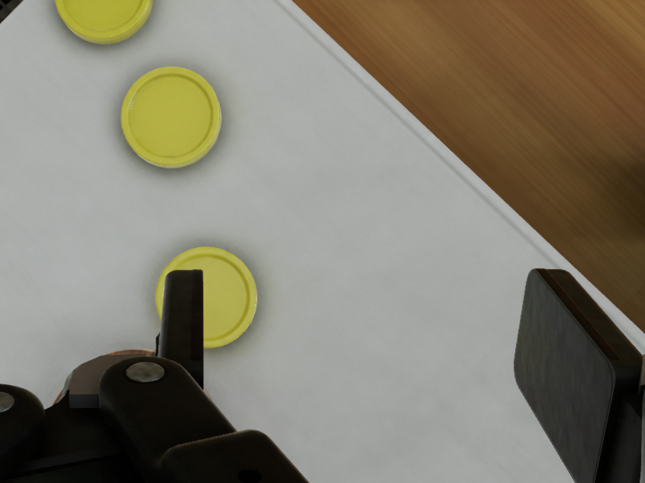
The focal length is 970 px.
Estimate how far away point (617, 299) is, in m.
0.915
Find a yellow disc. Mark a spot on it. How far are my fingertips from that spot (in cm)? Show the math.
Where the fingertips would meet: at (357, 309), depth ≈ 17.2 cm
Yellow disc: at (187, 117), depth ≈ 31.1 cm
Ahead = object depth - fingertip depth = 31.1 - 17.2 = 13.9 cm
Right of the fingertips ≈ -3.0 cm
Down from the fingertips ≈ -5.6 cm
Straight-line distance = √(ahead² + right² + down²) = √(13.9² + (-3.0)² + (-5.6)²) = 15.3 cm
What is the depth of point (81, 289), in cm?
31.7
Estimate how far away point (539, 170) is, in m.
0.930
